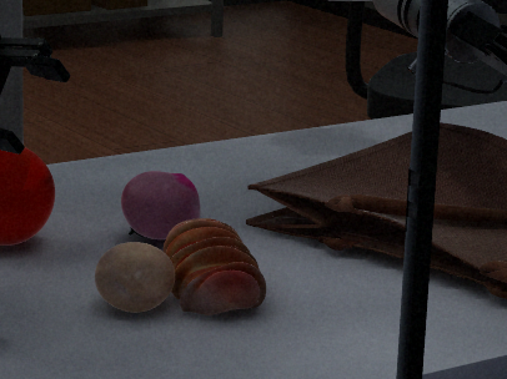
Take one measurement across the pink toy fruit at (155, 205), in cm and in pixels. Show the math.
True size ≈ 6.4 cm
Opposite edges: (121, 205), (199, 205)
Apparent size = 199 − 121 = 78 px
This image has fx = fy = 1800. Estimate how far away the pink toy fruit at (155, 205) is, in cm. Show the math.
Distance = focal length × true size / apparent size = 1800 × 6.4 / 78 = 147.7 cm
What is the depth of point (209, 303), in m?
1.30
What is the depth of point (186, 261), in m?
1.33
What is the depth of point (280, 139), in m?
1.80
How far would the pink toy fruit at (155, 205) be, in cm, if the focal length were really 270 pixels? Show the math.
Distance = focal length × true size / apparent size = 270 × 6.4 / 78 = 22.2 cm
